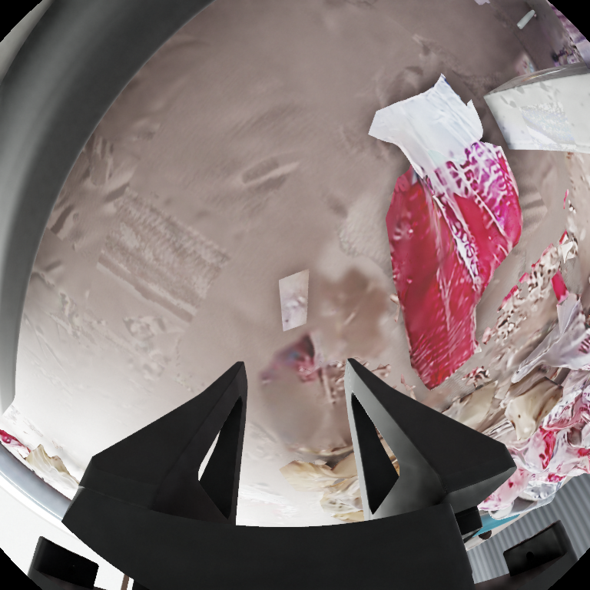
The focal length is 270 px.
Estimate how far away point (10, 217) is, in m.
0.073
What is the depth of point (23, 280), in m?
0.114
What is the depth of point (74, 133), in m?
0.078
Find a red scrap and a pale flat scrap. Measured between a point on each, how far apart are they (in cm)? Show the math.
Red scrap: at (452, 237), depth ≈ 15.4 cm
Pale flat scrap: at (299, 296), depth ≈ 17.7 cm
Gap across the image ≈ 10.9 cm
Depth gap = 17.7 - 15.4 = 2.3 cm
Distance = √(gap across the image² + depth gap²) = √(10.9² + 2.3²) = 11.1 cm
